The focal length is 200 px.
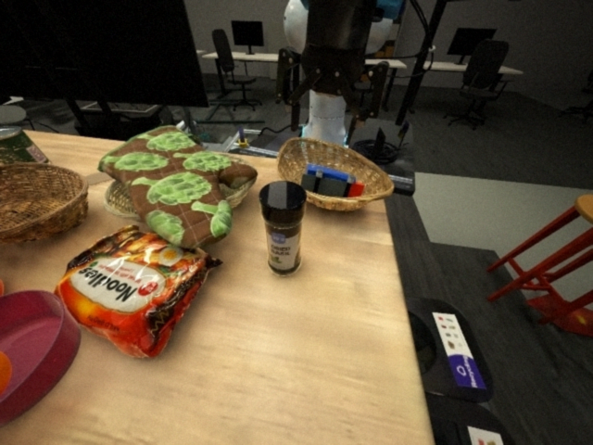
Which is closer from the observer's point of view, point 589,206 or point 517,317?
point 589,206

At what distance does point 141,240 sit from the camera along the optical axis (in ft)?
0.875

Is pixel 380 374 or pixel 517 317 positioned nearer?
pixel 380 374

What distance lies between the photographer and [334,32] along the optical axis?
21.7 cm

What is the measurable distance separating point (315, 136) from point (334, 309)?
0.551m

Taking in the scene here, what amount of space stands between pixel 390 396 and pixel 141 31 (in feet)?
5.546

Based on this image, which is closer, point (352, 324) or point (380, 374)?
point (380, 374)

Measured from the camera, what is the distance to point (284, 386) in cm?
19.9

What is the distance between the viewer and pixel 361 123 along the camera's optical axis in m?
0.291

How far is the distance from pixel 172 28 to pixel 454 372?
1864 millimetres

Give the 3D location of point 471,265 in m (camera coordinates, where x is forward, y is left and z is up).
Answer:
(1.497, -1.282, -0.316)

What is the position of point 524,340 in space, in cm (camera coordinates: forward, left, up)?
(114.8, -128.5, -66.5)

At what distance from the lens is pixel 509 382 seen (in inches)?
39.84

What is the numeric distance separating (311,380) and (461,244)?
1.951 m

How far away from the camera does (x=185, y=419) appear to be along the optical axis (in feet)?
0.592

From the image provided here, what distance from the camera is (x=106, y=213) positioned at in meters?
0.359

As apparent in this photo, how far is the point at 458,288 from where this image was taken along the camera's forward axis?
136.4cm
